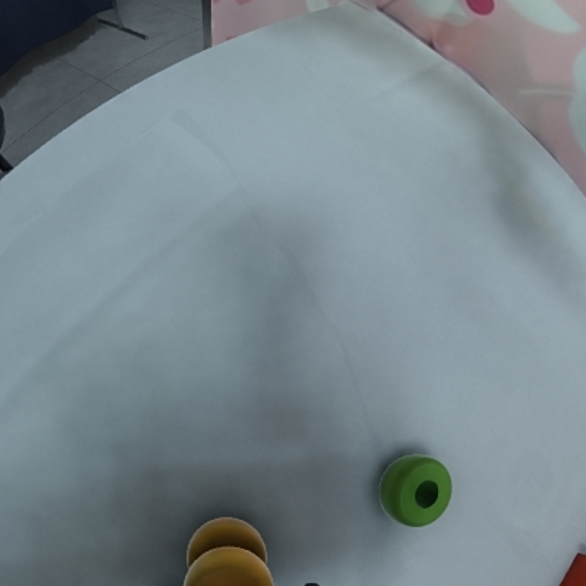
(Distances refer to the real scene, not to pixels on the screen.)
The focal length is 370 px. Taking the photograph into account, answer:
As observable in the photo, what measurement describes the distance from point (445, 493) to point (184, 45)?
5.596 feet

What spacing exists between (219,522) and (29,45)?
1747 mm

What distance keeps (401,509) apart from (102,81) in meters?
1.584

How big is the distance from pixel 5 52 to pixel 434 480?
171.6 cm

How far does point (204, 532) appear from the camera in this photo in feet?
0.328

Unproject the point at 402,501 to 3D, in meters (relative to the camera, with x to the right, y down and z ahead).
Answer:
(0.043, 0.072, 0.113)

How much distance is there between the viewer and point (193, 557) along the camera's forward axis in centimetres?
9.4

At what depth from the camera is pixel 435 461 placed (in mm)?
121

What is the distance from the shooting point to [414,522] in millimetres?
111

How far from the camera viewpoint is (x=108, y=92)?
1.124 meters

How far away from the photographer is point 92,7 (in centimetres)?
109.6

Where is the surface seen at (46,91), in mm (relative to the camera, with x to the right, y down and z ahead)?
(-934, -883, 1100)

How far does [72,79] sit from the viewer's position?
1136 millimetres

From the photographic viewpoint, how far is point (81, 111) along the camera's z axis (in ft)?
3.527

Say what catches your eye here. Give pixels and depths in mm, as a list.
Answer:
- red block (573, 576): 123 mm
- green bead (430, 496): 120 mm

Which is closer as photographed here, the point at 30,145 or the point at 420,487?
the point at 420,487
